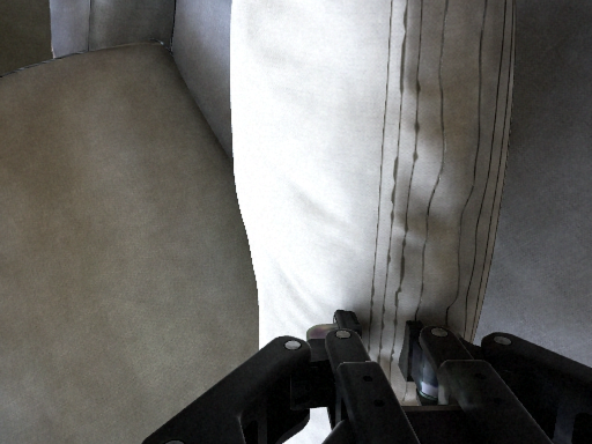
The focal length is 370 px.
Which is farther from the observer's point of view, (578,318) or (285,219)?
(578,318)

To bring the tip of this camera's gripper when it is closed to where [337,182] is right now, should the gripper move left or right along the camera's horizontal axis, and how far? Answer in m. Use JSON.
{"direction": "left", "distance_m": 0.018}

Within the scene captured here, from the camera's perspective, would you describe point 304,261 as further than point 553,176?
No

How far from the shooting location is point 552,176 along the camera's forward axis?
0.261 meters

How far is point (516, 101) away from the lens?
0.264 m

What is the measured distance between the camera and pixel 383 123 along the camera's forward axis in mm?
104

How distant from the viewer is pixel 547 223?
27.1cm

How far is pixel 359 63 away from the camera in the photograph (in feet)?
0.326

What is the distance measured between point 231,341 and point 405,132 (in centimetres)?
42.4

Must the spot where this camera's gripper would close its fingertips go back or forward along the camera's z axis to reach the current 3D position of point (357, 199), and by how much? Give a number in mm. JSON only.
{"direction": "back", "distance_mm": 49}

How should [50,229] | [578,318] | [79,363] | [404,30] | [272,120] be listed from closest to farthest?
[404,30] → [272,120] → [578,318] → [79,363] → [50,229]

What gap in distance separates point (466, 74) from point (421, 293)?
7.1cm

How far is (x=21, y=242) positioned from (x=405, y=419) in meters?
0.569

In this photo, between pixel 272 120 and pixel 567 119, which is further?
pixel 567 119

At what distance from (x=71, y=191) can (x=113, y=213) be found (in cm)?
7.2

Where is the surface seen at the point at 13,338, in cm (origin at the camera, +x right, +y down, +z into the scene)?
(-34.4, 14.2, 45.2)

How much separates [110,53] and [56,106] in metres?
0.148

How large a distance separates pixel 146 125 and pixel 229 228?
8.51 inches

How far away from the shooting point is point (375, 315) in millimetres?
139

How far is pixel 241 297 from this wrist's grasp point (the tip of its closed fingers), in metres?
0.352

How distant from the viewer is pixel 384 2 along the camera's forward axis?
8.8 cm

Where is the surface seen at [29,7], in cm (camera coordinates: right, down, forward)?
(-78.5, -63.2, 109.3)

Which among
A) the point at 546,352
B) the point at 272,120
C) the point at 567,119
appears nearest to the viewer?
the point at 546,352

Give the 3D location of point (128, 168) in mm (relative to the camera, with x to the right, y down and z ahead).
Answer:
(-246, -79, 547)

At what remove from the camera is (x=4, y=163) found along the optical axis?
0.539 metres

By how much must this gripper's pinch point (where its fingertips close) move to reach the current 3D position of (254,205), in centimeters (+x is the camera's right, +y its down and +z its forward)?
(-5.1, -4.9, 1.0)

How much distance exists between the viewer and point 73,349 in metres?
0.447
